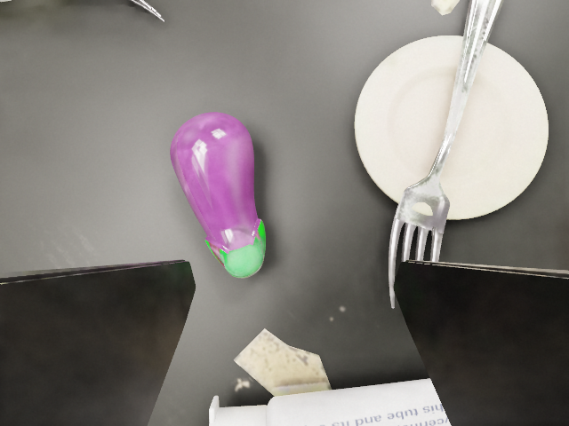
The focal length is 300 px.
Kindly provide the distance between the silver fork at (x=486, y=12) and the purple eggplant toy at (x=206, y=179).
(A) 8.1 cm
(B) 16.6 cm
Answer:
(B)
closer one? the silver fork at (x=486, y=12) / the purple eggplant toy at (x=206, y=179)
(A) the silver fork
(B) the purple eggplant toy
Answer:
(B)
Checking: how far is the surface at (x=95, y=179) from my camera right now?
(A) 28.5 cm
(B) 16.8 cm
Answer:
(B)
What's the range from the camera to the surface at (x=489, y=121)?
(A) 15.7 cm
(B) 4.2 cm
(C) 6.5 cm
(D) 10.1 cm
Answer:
(A)
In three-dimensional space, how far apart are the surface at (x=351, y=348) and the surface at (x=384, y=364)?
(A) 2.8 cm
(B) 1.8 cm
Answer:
(B)
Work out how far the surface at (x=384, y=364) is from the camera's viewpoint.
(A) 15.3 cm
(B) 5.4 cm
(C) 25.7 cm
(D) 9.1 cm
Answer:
(A)
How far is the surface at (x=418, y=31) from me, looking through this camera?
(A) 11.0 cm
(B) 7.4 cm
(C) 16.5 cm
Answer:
(C)
